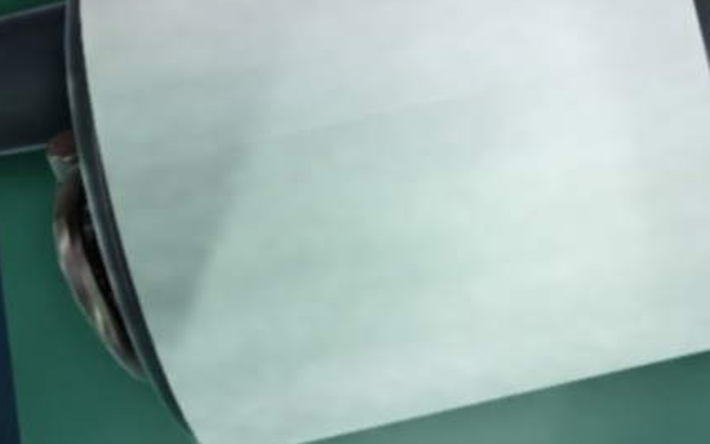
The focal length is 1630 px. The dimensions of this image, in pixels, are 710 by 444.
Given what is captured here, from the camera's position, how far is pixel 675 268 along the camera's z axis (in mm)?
94

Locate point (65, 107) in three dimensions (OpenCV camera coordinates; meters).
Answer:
(-0.021, -0.008, 0.120)

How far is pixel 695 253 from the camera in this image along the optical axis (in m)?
0.093

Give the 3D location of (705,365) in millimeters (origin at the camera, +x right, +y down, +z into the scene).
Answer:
(30, 12, 136)

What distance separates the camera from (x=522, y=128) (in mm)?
90

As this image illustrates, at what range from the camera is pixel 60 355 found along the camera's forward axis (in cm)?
13.9

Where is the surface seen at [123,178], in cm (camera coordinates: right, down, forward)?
(-1.3, -0.2, 9.2)

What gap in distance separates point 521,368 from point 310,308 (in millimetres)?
15

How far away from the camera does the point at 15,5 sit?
0.440ft

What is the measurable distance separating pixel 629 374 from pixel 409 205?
51mm

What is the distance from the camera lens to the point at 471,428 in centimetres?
13.8

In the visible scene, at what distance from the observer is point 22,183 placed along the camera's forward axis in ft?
0.449

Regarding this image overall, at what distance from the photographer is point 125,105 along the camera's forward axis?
0.092m

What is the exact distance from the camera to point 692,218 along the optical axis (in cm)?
9.2
